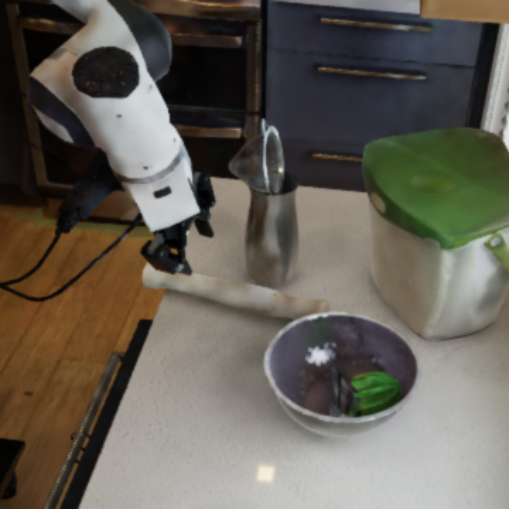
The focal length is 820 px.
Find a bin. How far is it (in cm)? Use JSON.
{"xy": [429, 222], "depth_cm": 106.0}
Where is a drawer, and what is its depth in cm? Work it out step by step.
Location: (299, 33)
Edge pixels: (267, 24), (479, 44)
Apparent size = sqrt((479 - 267)**2 + (44 - 24)**2) = 213 px
Actual size ~ 64.4 cm
Distance = focal length * actual size / apparent size = 820 * 64.4 / 213 = 247.9 cm
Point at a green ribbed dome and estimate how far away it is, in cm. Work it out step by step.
Location: (386, 389)
Edge pixels: (354, 397), (399, 385)
Apparent size = sqrt((399 - 354)**2 + (397 - 385)**2) = 47 px
Actual size ~ 6.1 cm
Distance = focal length * actual size / apparent size = 820 * 6.1 / 47 = 106.4 cm
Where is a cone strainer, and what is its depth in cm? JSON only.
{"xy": [263, 174], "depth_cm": 115.2}
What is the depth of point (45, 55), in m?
2.48
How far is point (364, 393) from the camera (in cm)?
103.6
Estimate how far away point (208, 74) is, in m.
2.51
